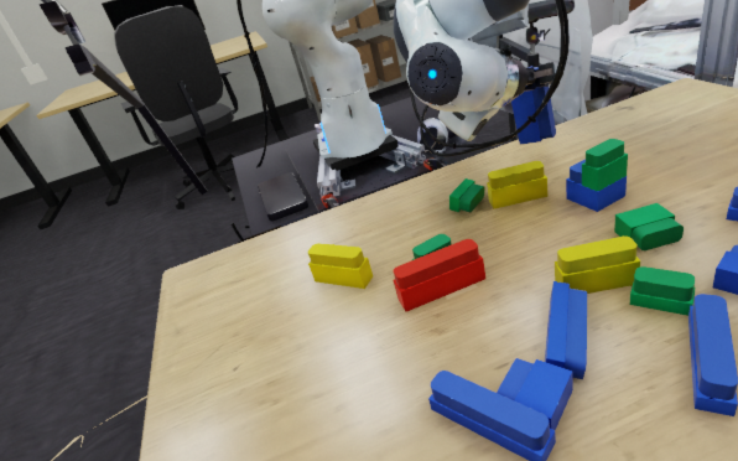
Input: The flat black box at pixel (284, 200) and the blue building block at pixel (529, 426): which one is nearer to the camera?
Output: Looks like the blue building block.
Input: When you look at this photo, can you tell me which of the two, point (701, 398) or the red block at pixel (419, 284), is positioned farther away from the camera that took it?
Output: It's the red block at pixel (419, 284).
Input: Work out how far the red block at pixel (419, 284) is from the blue building block at pixel (529, 426). Measure in mm.
Output: Somewhere around 250 mm.
Input: Camera distance of the upright blue block at pixel (711, 386)? Measure in mm.
Output: Estimated at 443 mm.
Input: Please determine how far apart the flat black box at pixel (284, 200) and point (701, 167) are. Measure in mm.
Output: About 825 mm.
